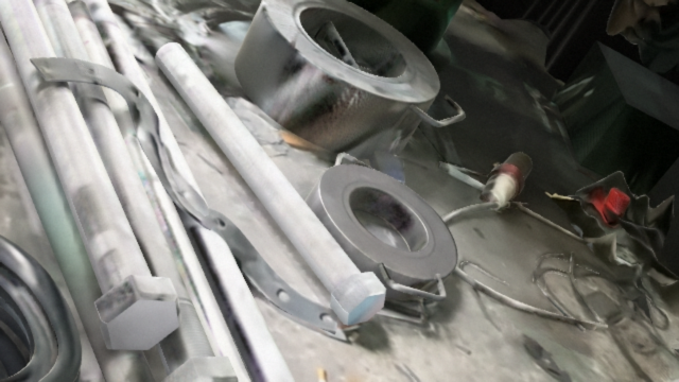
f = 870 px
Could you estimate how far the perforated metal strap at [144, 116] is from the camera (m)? ~1.36m
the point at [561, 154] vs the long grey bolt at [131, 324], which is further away The point at [561, 154]
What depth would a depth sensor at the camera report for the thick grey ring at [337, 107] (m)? ~1.64m
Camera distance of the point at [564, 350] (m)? ~1.53m
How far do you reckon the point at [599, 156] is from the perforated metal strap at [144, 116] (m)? ~1.22m
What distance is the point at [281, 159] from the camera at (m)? ~1.59m
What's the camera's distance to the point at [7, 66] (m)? ~1.35m
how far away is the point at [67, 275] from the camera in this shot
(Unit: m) ~1.10m
